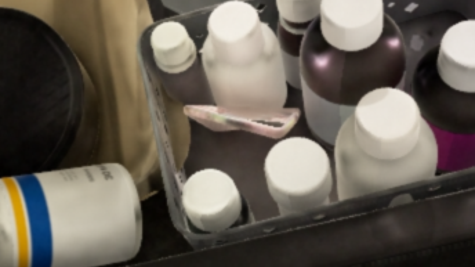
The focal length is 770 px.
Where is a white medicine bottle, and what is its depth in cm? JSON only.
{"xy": [402, 137], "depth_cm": 34.0}
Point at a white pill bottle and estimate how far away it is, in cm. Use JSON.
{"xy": [47, 238], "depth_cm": 40.2}
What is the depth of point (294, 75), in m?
0.46
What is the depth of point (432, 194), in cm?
37.6
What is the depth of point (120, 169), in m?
0.43
